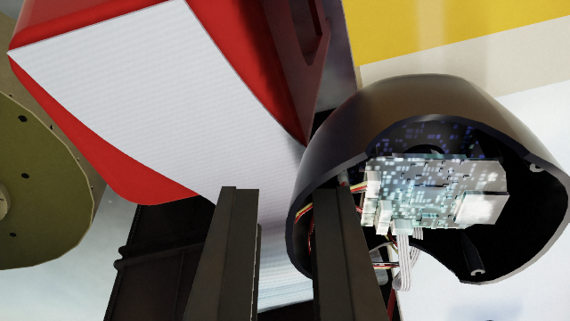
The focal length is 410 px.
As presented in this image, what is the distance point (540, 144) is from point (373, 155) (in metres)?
0.05

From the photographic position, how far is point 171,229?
0.93m

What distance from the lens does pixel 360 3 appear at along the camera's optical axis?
129 mm

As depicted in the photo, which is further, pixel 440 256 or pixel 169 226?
pixel 169 226

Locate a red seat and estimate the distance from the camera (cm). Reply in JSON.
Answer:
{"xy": [278, 65], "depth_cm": 45.9}

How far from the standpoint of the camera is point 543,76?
0.15 metres

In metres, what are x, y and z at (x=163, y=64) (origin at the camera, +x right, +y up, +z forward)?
(-0.133, 0.105, 0.443)

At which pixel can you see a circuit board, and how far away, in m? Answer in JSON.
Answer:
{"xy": [437, 189], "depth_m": 0.139}

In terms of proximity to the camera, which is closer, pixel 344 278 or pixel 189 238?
pixel 344 278

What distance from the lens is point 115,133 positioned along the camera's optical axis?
19.92 inches

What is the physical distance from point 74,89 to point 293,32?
278 mm

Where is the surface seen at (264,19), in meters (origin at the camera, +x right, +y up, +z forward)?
(-0.021, 0.147, 0.424)

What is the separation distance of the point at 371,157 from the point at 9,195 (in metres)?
0.80

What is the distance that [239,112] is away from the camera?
49.2cm

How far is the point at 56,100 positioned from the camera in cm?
46.9

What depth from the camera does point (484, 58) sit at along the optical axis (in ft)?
0.47

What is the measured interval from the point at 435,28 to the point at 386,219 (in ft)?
0.22

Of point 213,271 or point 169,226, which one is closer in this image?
point 213,271

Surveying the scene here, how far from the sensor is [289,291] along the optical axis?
661 mm
